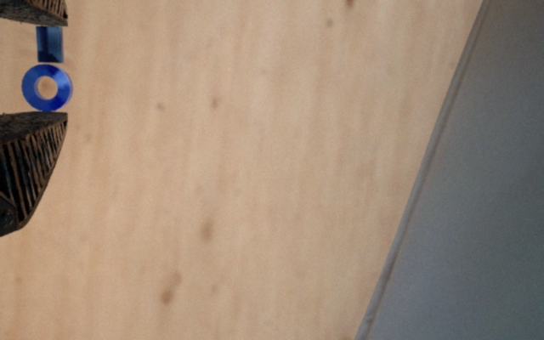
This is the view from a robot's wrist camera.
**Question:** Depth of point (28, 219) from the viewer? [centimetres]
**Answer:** 15.8 cm

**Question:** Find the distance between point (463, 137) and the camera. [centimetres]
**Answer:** 21.9 cm

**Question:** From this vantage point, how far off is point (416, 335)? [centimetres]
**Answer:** 19.6 cm

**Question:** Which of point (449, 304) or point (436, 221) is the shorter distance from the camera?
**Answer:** Point (449, 304)

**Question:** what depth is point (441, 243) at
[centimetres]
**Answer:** 20.4 cm

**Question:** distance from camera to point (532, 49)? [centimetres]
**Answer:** 18.7 cm

